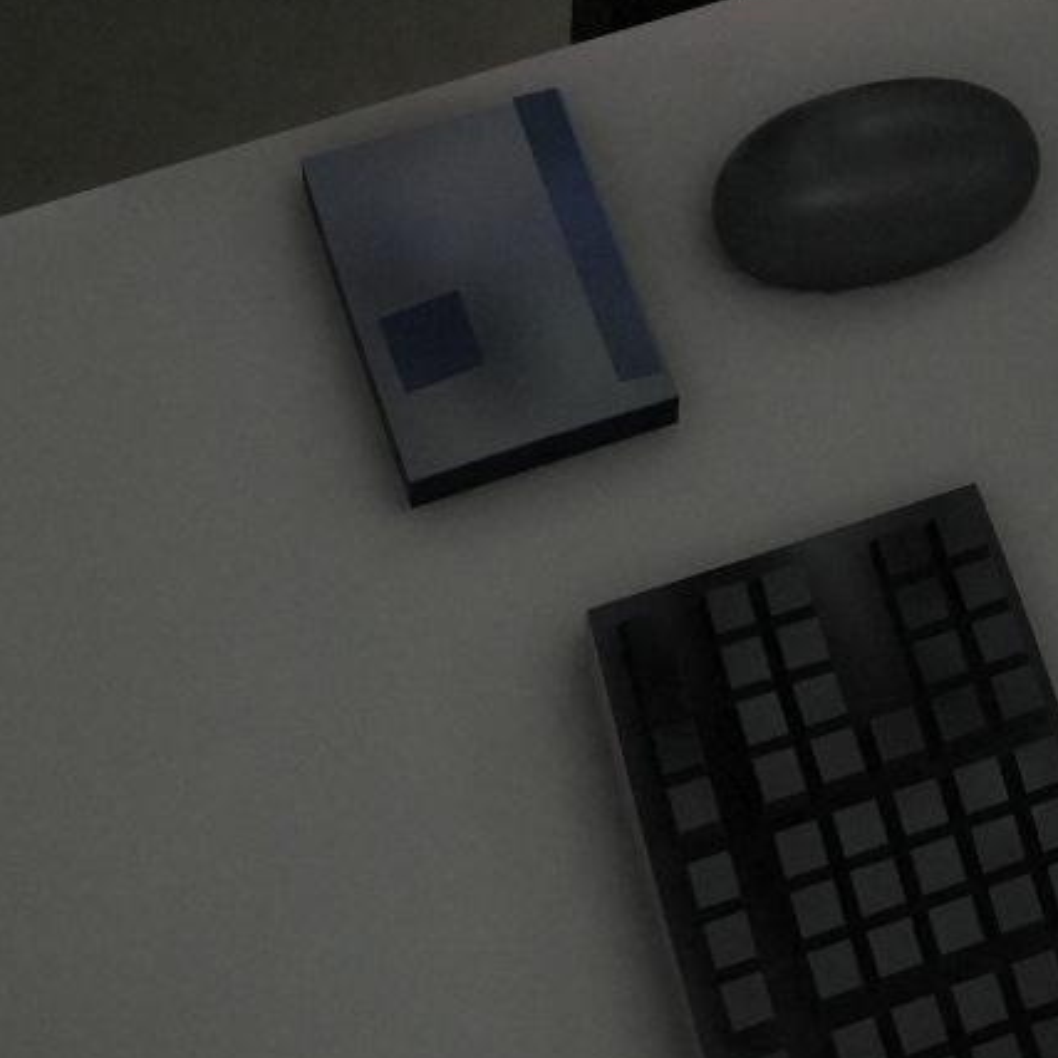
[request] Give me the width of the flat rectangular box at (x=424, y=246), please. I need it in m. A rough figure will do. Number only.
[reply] 0.08
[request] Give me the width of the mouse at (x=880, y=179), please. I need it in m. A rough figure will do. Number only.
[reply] 0.06
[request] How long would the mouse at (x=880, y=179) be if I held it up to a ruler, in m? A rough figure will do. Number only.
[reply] 0.10
